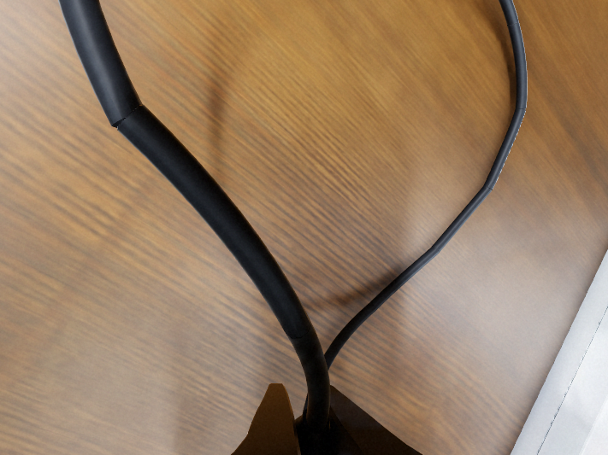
What's the distance to the spot at pixel (357, 277) from the camera position? Give it in centimeters. Number only. Answer: 15.4
Can you tell if the black charger cable located at (91, 22) is more than 5 cm away from the camera? Answer: No
Estimate the real-world distance between the white power strip located at (593, 422) and the spot at pixel (56, 82). Give it in centimeters. Number only. Answer: 26.5
Measure the straight-line distance from the spot at pixel (449, 24) to the black charger cable located at (91, 22). Give it in centimeters. Number only. Answer: 14.2
What is the depth value of the white power strip located at (593, 422)? Give it in centimeters. Number only. Answer: 20.9
Measure how far the spot at pixel (347, 97) and the spot at pixel (354, 78) are from each other. Give it in centimeters. Number only. Answer: 0.7
Estimate the camera's range to the spot at pixel (449, 24). Give it in centimeters. Number only. Answer: 13.6
